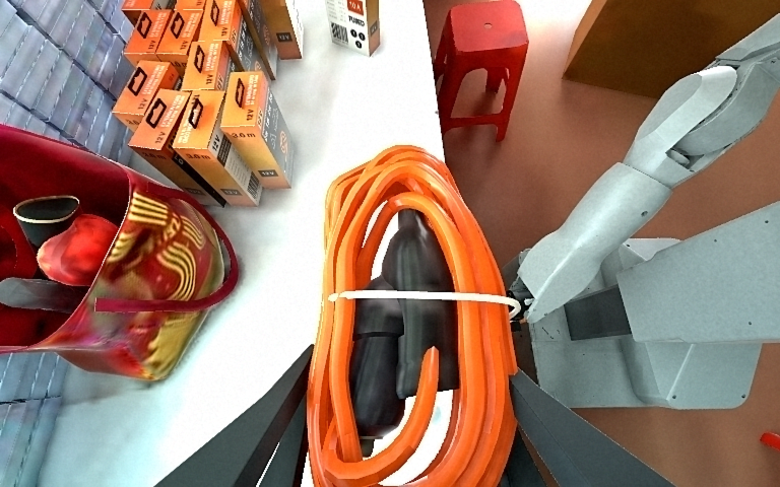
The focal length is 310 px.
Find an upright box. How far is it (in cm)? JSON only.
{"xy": [202, 151], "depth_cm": 42.7}
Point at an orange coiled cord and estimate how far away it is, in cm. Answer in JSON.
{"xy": [391, 352], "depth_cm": 10.0}
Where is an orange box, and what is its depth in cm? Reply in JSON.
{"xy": [132, 99], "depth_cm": 45.2}
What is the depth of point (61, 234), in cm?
36.4
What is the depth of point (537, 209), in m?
1.412
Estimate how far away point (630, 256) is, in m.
0.934
